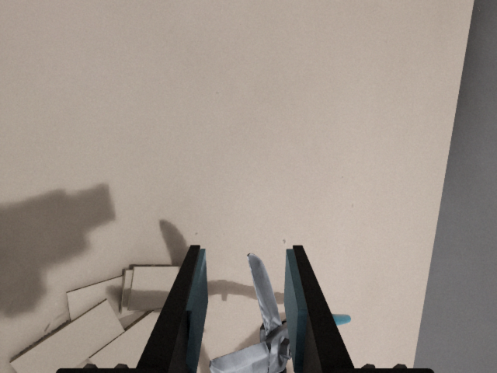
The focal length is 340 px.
**Along the gripper's pointing direction, how far is the fingertip plane from point <143, 336>?
A. 20.0 cm B. 10.5 cm**
B

**Along the gripper's pointing direction, how far is the fingertip plane from point <88, 325>?
A. 16.0 cm B. 8.4 cm**
B

**Along the gripper's pointing direction, how far is the fingertip plane from point <35, 371>?
A. 10.1 cm B. 5.6 cm C. 18.0 cm D. 32.2 cm**
B

**Tell me whether point <35, 371> is above or below the gripper axis in the wrist view, and how far.
A. down by 12.4 cm B. up by 12.4 cm**
A

**how far should the hand go to the side and up or down to be in front of point <143, 336>
A. left by 9.2 cm, down by 14.0 cm B. right by 9.2 cm, up by 14.0 cm C. left by 9.2 cm, up by 14.0 cm D. right by 9.2 cm, down by 14.0 cm**
A

**Where's point <88, 325> relative to the claw, left or right?
A. right B. left**
B

